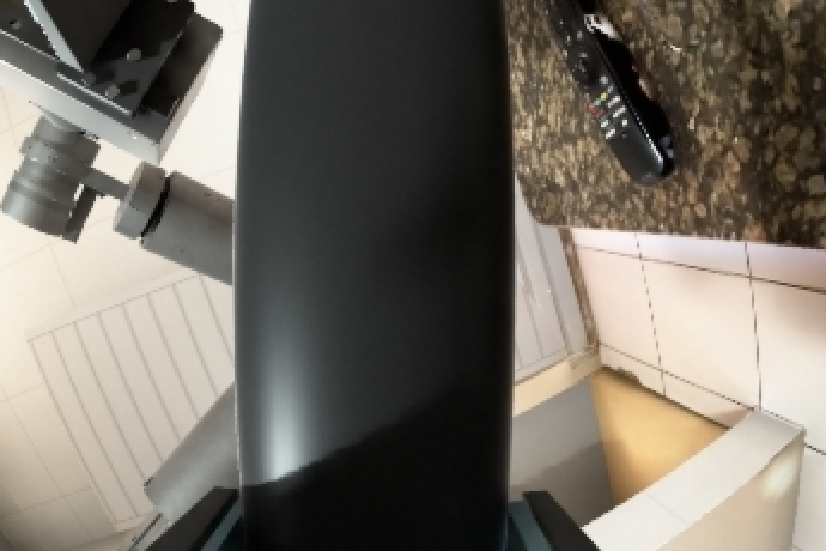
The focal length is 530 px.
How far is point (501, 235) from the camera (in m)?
0.065
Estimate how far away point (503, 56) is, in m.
0.068
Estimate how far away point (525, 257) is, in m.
1.987
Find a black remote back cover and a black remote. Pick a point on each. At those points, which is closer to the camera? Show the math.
Black remote back cover: at (345, 216), depth ≈ 6.1 cm
Black remote: at (590, 53), depth ≈ 30.5 cm
Comparison: 6.1 < 30.5
Answer: black remote back cover
